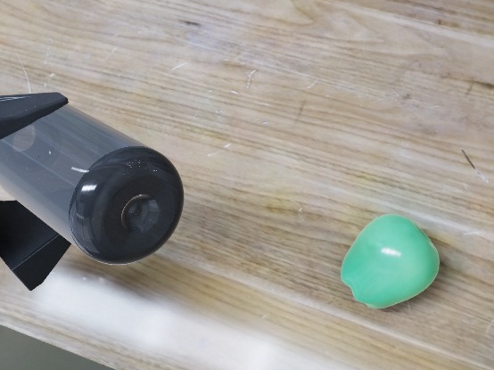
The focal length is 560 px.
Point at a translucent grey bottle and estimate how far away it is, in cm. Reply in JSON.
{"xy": [136, 199], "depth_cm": 27.7}
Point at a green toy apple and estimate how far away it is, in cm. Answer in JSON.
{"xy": [394, 275], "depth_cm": 42.0}
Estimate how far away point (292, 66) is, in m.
0.532
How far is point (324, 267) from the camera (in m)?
0.492
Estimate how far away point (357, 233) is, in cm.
49.5
